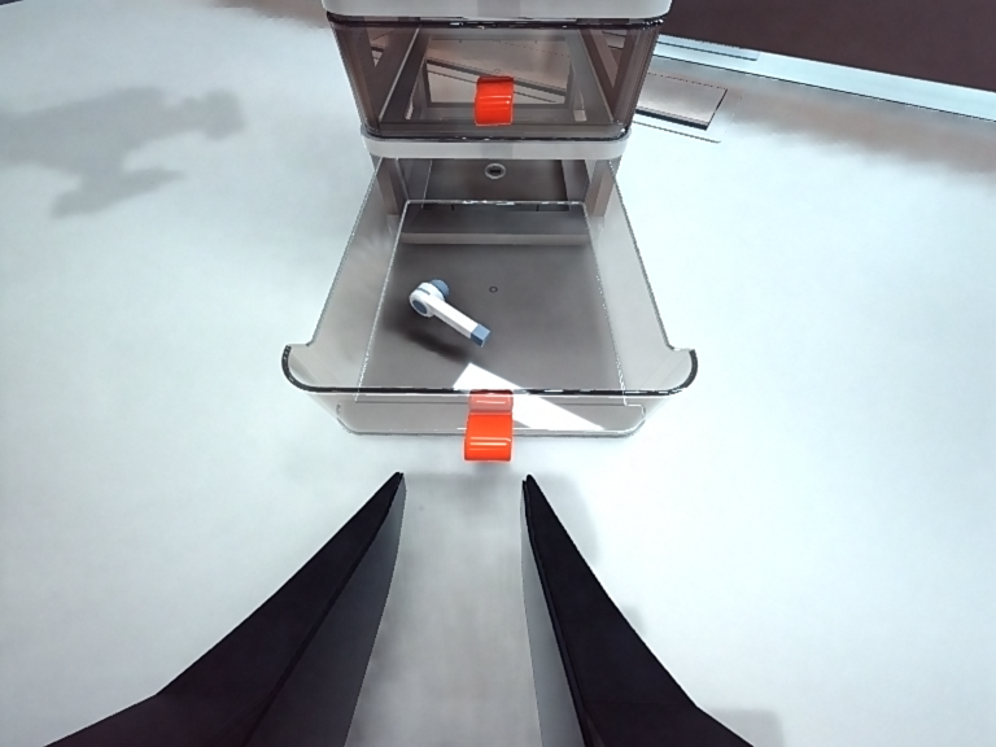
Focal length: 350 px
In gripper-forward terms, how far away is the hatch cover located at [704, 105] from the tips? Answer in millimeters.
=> 307 mm
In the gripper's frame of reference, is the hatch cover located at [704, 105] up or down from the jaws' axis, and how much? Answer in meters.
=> up by 0.145 m
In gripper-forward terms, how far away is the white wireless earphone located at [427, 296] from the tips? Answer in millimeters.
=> 77 mm
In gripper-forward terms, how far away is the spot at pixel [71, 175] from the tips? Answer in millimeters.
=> 204 mm
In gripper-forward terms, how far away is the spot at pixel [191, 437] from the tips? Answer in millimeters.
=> 36 mm
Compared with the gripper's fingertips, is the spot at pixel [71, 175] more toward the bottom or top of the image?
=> top
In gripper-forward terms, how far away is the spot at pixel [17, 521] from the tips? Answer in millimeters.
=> 7 mm
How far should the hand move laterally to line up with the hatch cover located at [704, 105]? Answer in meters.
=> right by 0.190 m
